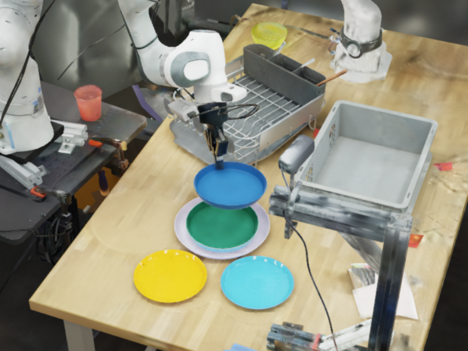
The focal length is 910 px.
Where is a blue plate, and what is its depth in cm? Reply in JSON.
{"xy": [233, 192], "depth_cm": 226.6}
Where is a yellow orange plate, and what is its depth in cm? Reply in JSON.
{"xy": [169, 268], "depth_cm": 222.3}
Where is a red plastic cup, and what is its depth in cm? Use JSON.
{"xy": [89, 103], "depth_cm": 256.6}
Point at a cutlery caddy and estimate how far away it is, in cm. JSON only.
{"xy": [264, 61], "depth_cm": 268.6}
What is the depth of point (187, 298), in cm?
213.5
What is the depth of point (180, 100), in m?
2.290
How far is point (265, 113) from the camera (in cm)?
267.4
